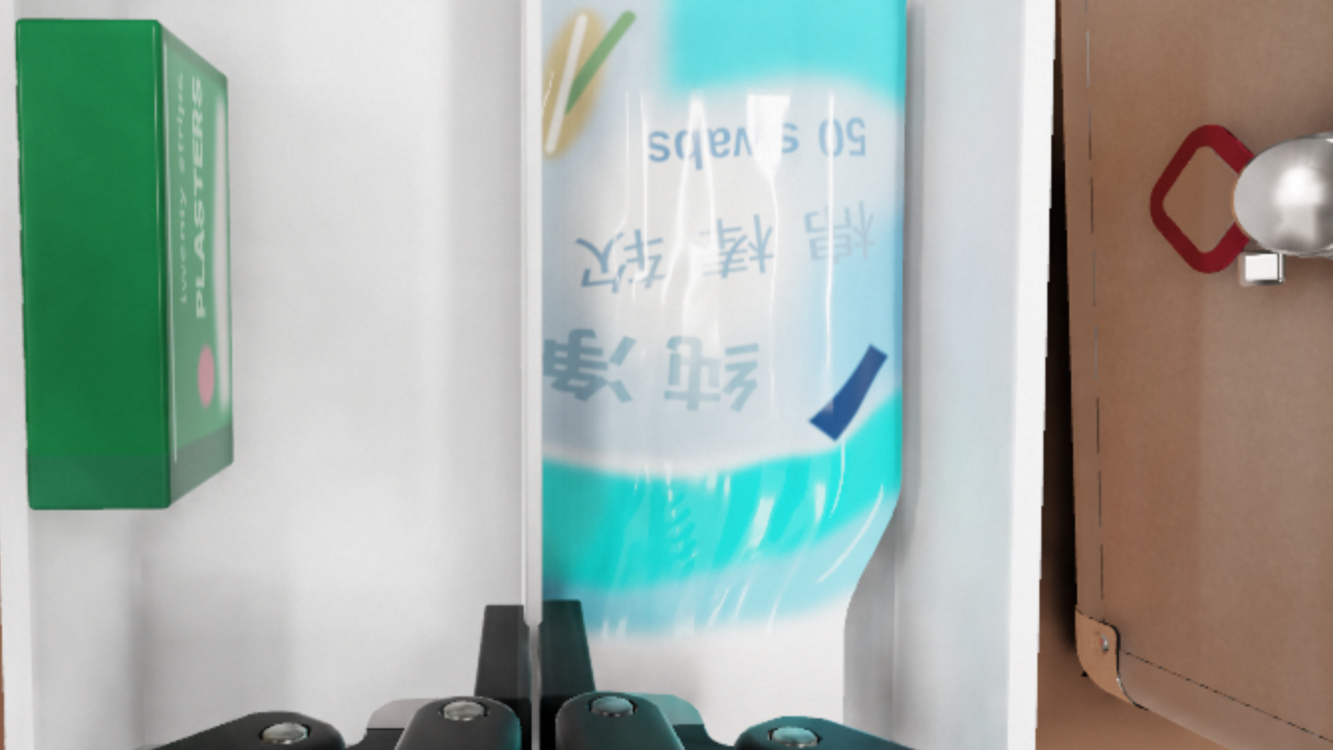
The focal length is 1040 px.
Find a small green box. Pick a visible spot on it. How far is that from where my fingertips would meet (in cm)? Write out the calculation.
Where the fingertips would meet: pixel (532, 676), depth ≈ 15.6 cm
Small green box: pixel (98, 413), depth ≈ 13.7 cm
Forward = object depth - fingertip depth = 13.7 - 15.6 = -1.9 cm
Right of the fingertips ≈ -5.8 cm
Down from the fingertips ≈ -4.1 cm
Distance = sqrt(forward^2 + right^2 + down^2) = sqrt((-1.9)^2 + (-5.8)^2 + (-4.1)^2) = 7.4 cm
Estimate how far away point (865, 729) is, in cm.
17.8
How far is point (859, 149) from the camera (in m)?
0.15
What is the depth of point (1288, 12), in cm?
20.7
